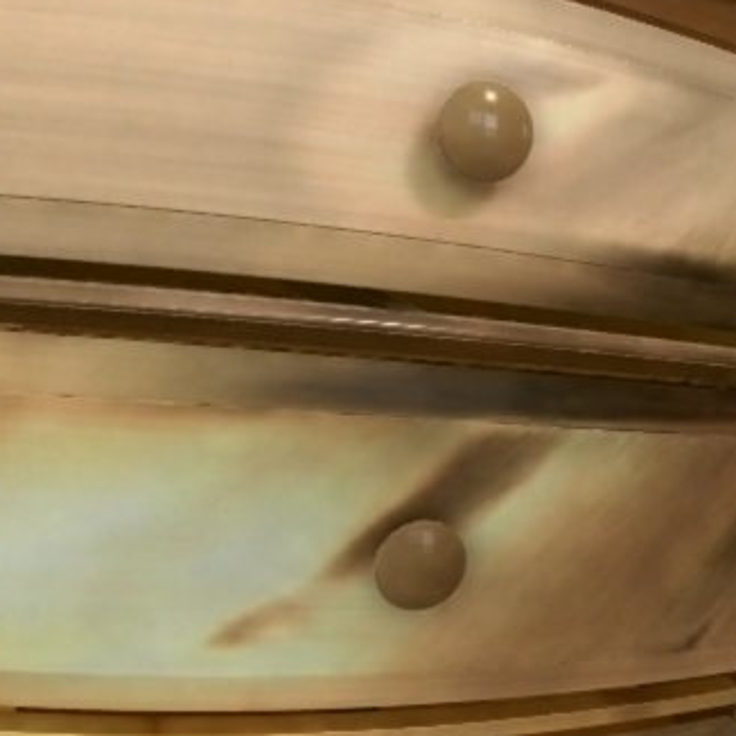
Operator: From this vantage point, how far off is the spot at (260, 154) in inches? Round it. Don't use digits.
Robot: fourteen inches
Operator: What's the depth of the spot at (186, 104) in this frame in inches? Round it. Don't use digits.
Robot: fourteen inches
Operator: Between the spot at (542, 211) and the spot at (448, 606), how far is it in inches? Round it. Don't use digits.
Robot: eight inches
Operator: closest to cam between the spot at (253, 278) and the spot at (628, 14)?
Robot: the spot at (628, 14)
Operator: Give the depth of the spot at (448, 606) relative to the camera. Give it in inches. Round it. Don't use digits.
Robot: seventeen inches
Operator: I'd like the distance from the camera to the spot at (574, 91). Give it in inches. Round it. Don't use digits.
Robot: fifteen inches
